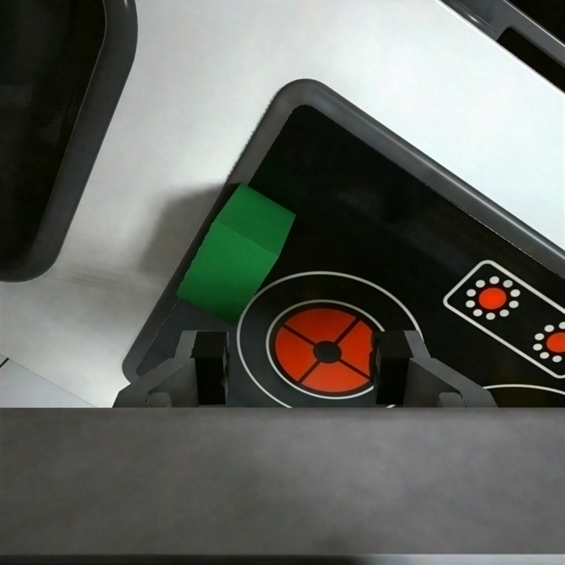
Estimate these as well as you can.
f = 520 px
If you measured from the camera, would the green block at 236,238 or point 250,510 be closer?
Point 250,510
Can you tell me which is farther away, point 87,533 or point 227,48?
Point 227,48
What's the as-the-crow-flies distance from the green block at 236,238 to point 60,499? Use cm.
10.7 cm
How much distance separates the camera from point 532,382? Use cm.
23.7 cm
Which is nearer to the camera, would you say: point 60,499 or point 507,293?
Point 60,499
